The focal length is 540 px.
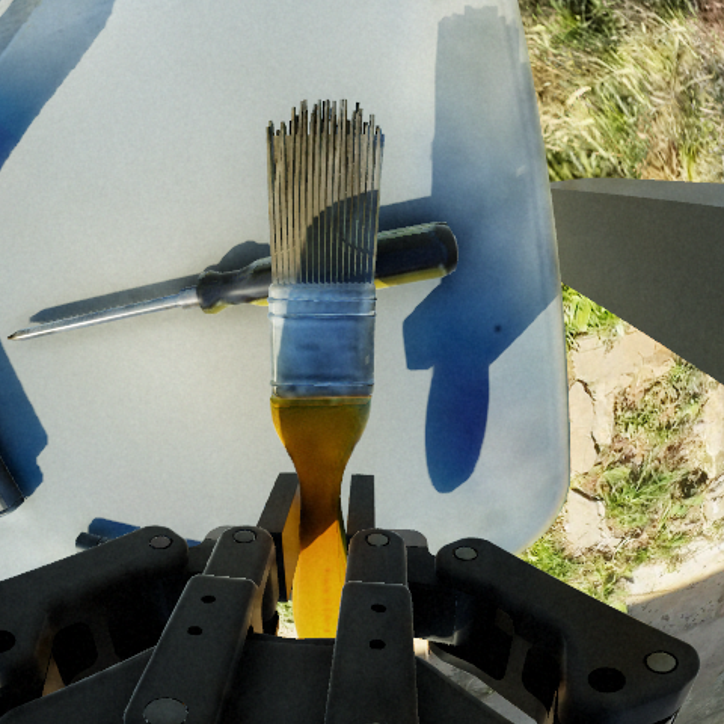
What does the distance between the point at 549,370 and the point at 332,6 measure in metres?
0.15

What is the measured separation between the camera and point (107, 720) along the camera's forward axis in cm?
6.0

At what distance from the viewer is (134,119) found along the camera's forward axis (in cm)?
16.9

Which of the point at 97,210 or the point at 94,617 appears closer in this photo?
the point at 94,617

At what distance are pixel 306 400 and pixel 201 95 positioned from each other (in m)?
0.11

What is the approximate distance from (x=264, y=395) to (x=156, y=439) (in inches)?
2.04

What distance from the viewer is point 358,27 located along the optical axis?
6.22 inches

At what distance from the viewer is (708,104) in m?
0.77

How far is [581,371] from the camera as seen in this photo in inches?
36.65

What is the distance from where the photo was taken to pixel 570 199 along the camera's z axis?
23.45 inches

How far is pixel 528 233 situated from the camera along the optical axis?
0.586 feet

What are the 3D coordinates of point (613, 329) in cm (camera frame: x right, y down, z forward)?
(45.4, -5.1, 90.4)

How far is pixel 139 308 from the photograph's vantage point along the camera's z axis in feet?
0.59

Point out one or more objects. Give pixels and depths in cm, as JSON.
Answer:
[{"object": "grey bit case", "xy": [9, 504], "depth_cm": 20.5}, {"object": "paint brush", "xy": [335, 365], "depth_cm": 13.3}]

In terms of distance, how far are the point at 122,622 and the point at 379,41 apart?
0.609ft

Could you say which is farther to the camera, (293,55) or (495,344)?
(495,344)

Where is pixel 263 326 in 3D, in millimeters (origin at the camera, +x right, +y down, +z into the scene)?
(-35, -12, 191)
